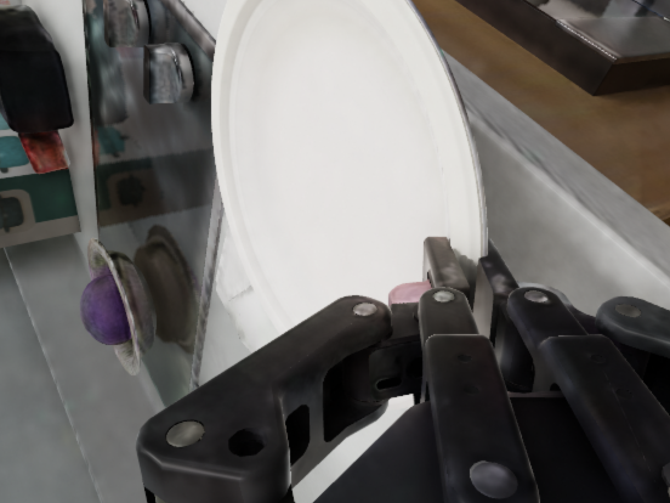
Question: does pixel x=6, y=376 sit further than 1m away from the lens
(Y/N)
Answer: N.

Question: Estimate the distance from the camera to the hob knob at x=128, y=7.
Answer: 0.413m.

Question: What's the camera depth reading for pixel x=620, y=424?
Answer: 0.079m.

Question: 0.2m — is pixel x=492, y=304 closer than that to the camera? (Y/N)
Answer: Y.

Question: Which one is closer up, pixel x=52, y=139 or pixel x=342, y=343?
Answer: Pixel x=342, y=343.

